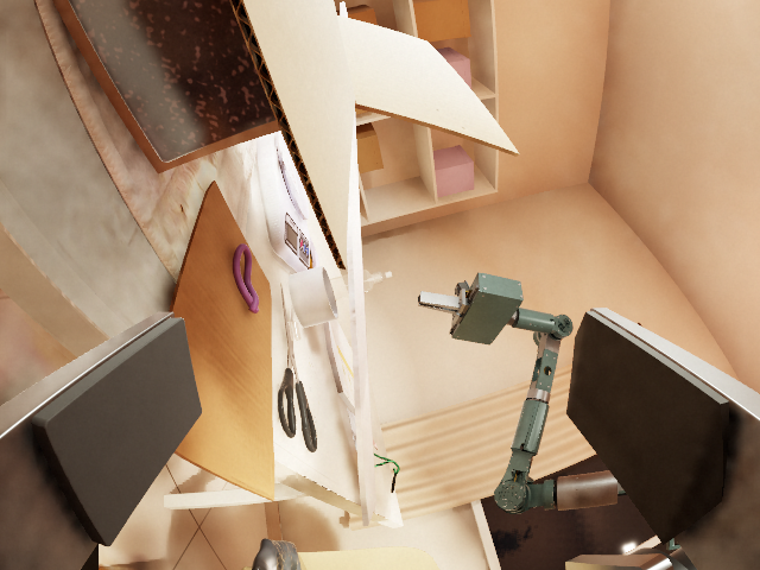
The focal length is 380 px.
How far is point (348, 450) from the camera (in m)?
0.565
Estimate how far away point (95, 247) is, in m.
0.137
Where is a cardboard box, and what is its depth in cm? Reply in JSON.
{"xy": [298, 75], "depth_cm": 8.9}
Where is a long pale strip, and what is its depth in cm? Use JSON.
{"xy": [361, 419], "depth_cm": 51.6}
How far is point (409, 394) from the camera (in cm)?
193.7
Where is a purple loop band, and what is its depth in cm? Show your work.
Position in the image: (248, 298)
Endpoints: (238, 244), (249, 311)
Apparent span = sqrt((249 - 238)^2 + (311 - 244)^2) = 68 px
Physical span ≈ 5.3 cm
Distance from the camera = focal length * physical span / apparent span = 380 * 5.3 / 68 = 29.6 cm
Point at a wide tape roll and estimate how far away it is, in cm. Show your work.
Position in the image: (314, 293)
Endpoints: (305, 270), (319, 324)
Apparent span = sqrt((319 - 305)^2 + (324 - 270)^2) = 56 px
Physical span ≈ 7.5 cm
Distance from the camera = focal length * physical span / apparent span = 380 * 7.5 / 56 = 50.9 cm
